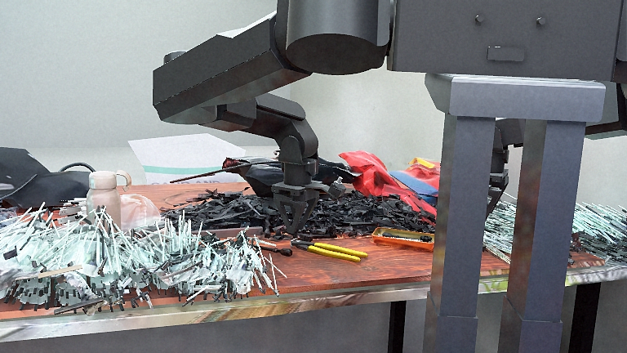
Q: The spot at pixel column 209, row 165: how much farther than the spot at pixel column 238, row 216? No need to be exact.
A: 1.0 metres
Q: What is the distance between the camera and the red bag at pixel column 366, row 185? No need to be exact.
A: 1.6 metres
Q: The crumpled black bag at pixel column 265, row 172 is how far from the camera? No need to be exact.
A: 1.5 metres
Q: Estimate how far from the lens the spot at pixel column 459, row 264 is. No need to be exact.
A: 0.7 metres
